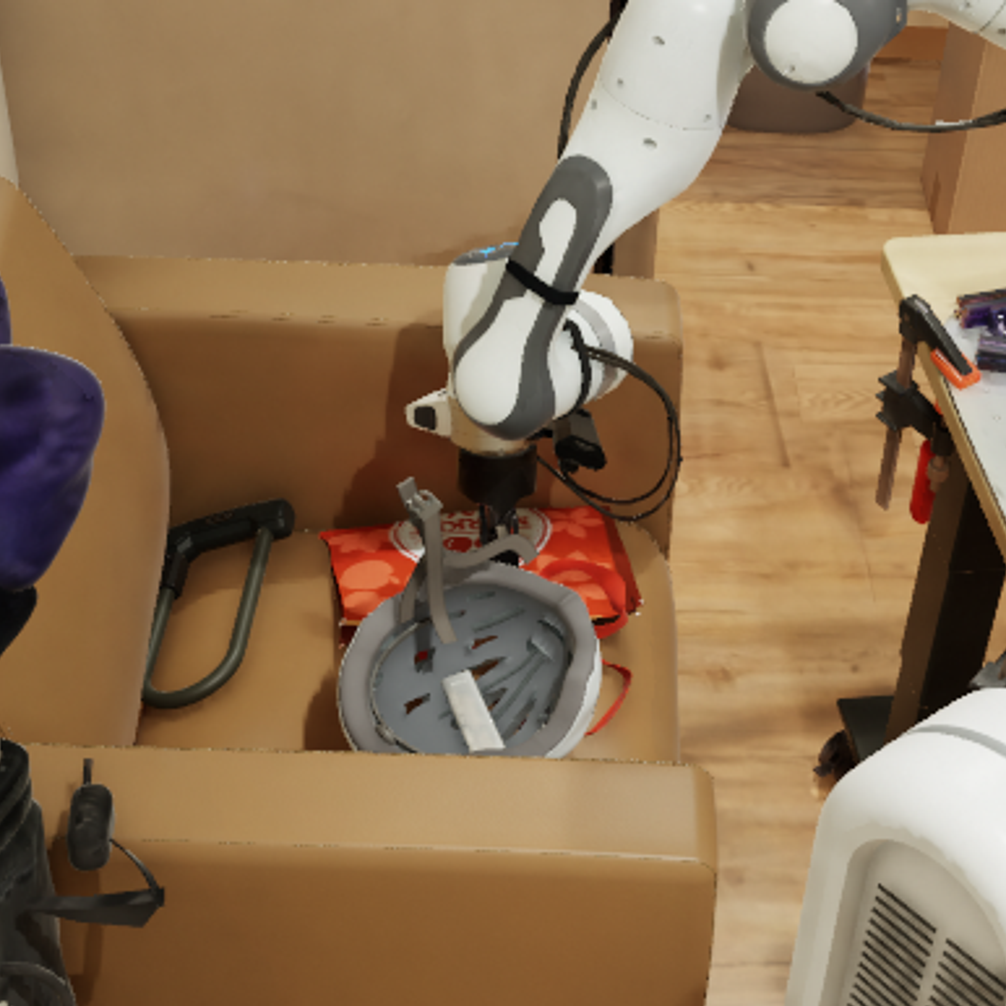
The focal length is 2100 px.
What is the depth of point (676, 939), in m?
1.63
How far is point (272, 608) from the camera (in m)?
2.08
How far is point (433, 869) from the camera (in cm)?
157.4
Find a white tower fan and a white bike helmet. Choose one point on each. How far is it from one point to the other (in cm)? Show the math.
White tower fan: at (994, 890), depth ≈ 114.7 cm
White bike helmet: at (559, 671), depth ≈ 191.5 cm
Gap in the image plane ≈ 26.9 cm
Depth gap = 191.5 - 114.7 = 76.8 cm
Distance = √(gap in the image plane² + depth gap²) = √(26.9² + 76.8²) = 81.4 cm
